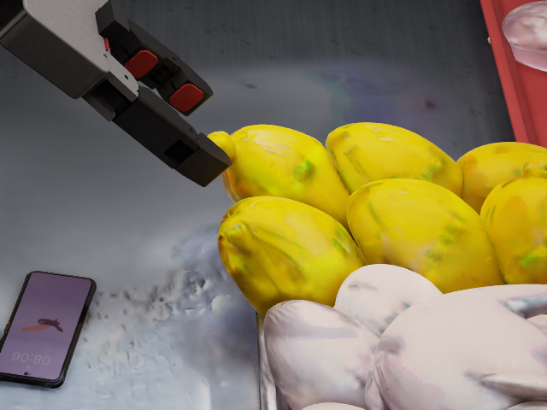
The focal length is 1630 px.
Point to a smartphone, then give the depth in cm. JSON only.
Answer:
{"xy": [49, 298], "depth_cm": 184.5}

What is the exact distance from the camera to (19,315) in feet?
5.983

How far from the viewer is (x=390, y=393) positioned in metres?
1.581

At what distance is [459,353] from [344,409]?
13.5 centimetres

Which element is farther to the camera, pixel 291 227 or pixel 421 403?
pixel 291 227

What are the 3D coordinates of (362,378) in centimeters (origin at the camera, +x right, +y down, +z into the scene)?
(9.0, 17.5, 164.0)

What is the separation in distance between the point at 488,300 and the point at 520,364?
0.281 feet

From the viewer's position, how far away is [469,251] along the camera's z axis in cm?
172.0

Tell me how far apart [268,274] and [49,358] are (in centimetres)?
26.6

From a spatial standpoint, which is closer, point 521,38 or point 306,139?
point 306,139

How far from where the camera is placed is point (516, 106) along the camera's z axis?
208.6 cm

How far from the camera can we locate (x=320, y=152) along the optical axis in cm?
181.5

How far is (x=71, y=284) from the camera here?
1.863m

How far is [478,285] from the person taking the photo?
1.726 meters

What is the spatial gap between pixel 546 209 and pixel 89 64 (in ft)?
1.635

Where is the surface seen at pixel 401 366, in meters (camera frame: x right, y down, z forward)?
(0.124, 0.157, 1.578)

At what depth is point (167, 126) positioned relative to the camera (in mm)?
1657
